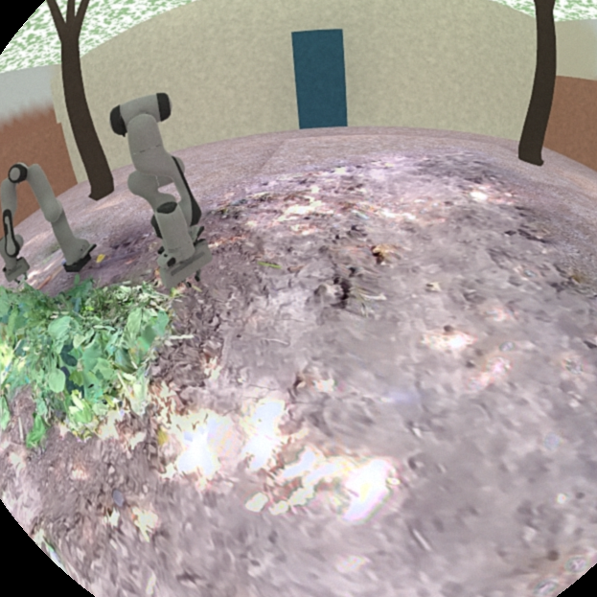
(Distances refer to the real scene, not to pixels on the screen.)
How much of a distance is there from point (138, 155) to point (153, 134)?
76 millimetres

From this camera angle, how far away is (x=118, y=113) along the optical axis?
569 mm

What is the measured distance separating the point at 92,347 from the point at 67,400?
18.5 centimetres

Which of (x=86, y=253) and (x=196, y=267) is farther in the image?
(x=86, y=253)

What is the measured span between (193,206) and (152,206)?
309 millimetres

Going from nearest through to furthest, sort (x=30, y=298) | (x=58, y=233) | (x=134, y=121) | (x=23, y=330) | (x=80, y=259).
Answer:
(x=134, y=121) < (x=23, y=330) < (x=30, y=298) < (x=58, y=233) < (x=80, y=259)

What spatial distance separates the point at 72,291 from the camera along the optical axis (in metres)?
1.014

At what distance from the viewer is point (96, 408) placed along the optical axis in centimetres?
58.5

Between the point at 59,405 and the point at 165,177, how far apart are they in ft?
3.026

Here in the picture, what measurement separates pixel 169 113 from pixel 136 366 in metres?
0.784

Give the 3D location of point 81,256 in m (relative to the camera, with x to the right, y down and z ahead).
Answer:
(-1.296, -0.214, 1.249)

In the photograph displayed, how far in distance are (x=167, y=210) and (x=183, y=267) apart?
204 mm

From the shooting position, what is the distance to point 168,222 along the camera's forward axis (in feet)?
2.367

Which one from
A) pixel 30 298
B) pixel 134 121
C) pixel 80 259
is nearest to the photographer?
pixel 134 121

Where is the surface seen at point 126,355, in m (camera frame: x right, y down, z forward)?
(-0.515, 0.176, 0.695)

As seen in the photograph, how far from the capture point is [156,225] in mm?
761

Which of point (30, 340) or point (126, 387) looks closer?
point (126, 387)

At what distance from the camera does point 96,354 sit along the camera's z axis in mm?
660

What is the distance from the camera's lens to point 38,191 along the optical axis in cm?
90.6

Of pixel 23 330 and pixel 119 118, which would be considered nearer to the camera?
pixel 119 118

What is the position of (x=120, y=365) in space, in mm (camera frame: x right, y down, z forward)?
(-514, 199, 654)

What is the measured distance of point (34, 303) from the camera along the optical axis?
0.808 m

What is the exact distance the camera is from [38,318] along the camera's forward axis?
0.821m
